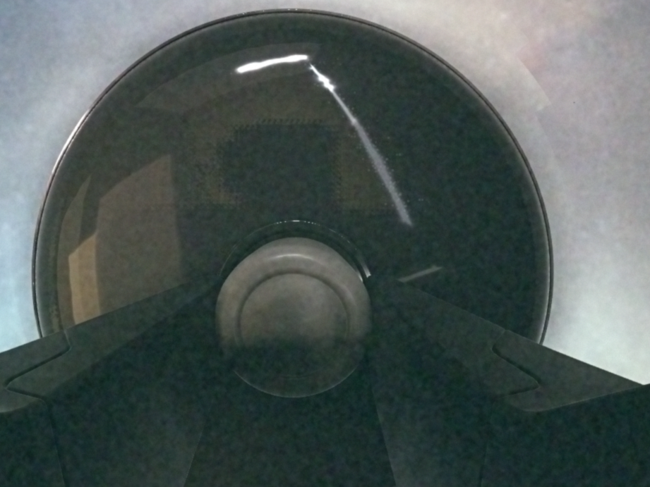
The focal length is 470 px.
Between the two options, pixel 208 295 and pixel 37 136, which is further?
pixel 37 136

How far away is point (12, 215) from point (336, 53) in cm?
9.0

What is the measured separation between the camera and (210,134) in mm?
90

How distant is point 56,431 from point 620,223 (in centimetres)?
12.1

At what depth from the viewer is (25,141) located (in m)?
0.114

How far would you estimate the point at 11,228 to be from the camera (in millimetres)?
118

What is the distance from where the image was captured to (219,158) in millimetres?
90

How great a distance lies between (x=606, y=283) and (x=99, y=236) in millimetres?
118

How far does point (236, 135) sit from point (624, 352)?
0.339 feet

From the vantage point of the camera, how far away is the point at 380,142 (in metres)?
0.091

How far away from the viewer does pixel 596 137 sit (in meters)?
0.111

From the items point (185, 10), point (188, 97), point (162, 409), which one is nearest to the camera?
point (162, 409)

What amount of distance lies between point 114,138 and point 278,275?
45 millimetres

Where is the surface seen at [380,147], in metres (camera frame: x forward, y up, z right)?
(0.091, 0.019, 0.011)

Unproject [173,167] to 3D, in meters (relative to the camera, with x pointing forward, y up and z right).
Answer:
(0.091, 0.015, -0.029)

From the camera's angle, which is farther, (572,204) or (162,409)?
(572,204)

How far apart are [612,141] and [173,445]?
4.32 inches

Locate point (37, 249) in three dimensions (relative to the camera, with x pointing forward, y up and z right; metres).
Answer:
(0.097, -0.001, -0.060)

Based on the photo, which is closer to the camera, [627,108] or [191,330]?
[191,330]

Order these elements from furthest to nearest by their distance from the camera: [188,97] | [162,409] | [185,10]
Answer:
[185,10], [188,97], [162,409]

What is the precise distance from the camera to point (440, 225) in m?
0.094

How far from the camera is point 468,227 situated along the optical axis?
9.4 cm

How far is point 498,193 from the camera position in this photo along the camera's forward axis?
9.5 centimetres
